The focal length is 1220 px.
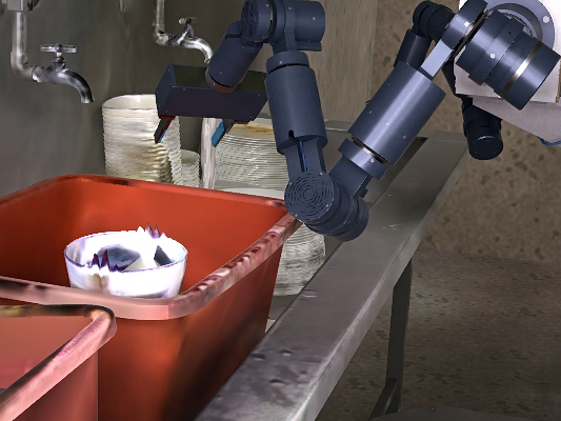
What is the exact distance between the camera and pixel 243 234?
1.97 meters

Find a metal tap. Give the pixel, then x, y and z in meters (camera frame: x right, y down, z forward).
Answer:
(183,40), at (-0.184, -0.323, 2.311)

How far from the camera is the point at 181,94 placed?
1820 mm

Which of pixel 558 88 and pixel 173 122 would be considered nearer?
pixel 558 88

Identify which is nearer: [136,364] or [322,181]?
[136,364]

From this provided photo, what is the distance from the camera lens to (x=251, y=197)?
1.96 meters

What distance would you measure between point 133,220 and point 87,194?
0.09 metres

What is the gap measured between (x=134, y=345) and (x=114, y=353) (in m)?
0.03

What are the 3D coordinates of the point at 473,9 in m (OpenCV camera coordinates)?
(0.261, -0.272, 1.645)

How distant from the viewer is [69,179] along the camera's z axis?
2030mm

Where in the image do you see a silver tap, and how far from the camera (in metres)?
(73,77), 1.766 metres

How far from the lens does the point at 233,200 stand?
6.455ft

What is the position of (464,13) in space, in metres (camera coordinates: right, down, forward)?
(0.249, -0.267, 1.642)

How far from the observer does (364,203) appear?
68.77 inches

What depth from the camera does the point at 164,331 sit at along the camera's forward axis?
1484 mm

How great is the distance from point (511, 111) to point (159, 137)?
0.59 metres

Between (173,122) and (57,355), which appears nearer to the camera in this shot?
(57,355)

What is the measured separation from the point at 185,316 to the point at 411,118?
1.374 feet

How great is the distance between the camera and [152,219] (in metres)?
2.02
